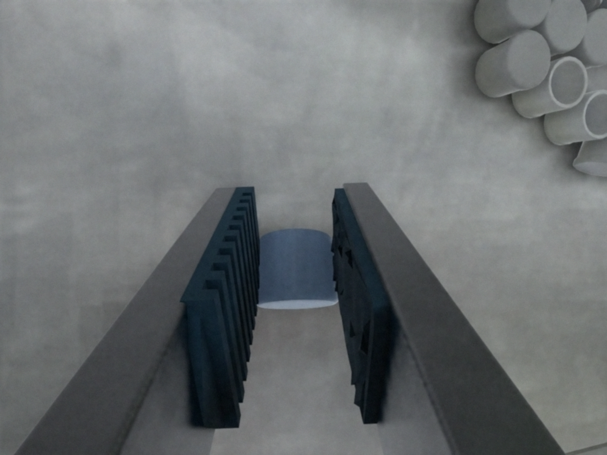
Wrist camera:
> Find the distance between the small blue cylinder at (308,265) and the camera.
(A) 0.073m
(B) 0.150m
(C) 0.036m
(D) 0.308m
(A)
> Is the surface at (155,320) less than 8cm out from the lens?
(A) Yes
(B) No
(A)
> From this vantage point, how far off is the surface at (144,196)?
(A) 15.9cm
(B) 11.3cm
(B)
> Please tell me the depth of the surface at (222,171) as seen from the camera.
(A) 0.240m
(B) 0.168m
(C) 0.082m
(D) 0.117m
(D)
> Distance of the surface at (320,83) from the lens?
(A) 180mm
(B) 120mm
(B)
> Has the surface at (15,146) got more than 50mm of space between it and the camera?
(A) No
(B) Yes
(B)
